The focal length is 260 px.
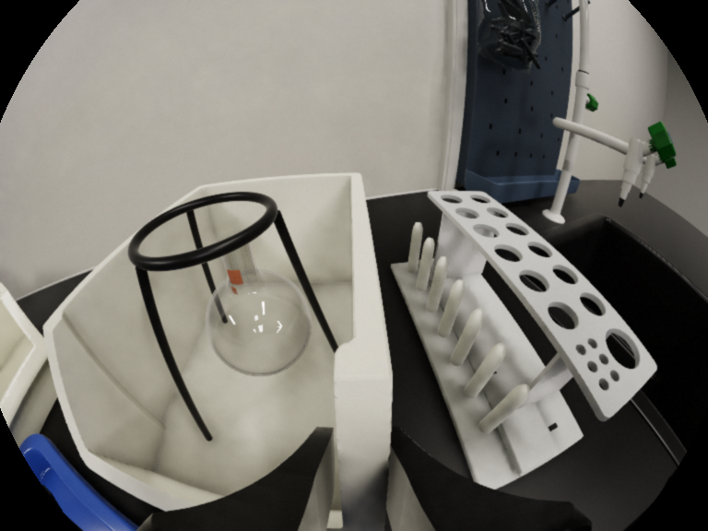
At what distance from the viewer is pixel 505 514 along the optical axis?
0.074ft

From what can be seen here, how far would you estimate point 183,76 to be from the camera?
0.769 ft

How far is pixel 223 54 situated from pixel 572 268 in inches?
17.57

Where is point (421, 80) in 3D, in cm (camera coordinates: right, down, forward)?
(11.6, -31.6, 36.3)

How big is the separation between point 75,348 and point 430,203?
0.491m

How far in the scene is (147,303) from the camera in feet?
0.289

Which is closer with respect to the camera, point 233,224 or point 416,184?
point 233,224

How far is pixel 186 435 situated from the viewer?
0.128 meters

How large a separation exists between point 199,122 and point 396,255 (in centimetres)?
32.6

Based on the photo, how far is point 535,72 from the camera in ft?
1.213

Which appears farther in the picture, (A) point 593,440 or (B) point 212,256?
(A) point 593,440

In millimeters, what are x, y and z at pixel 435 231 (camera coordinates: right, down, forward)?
(118, -49, 366)

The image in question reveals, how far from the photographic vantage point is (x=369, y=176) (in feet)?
1.434

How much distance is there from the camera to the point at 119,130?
0.749ft

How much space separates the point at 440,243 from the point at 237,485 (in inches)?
9.92

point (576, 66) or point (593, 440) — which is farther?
point (576, 66)

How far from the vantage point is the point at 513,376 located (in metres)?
0.170
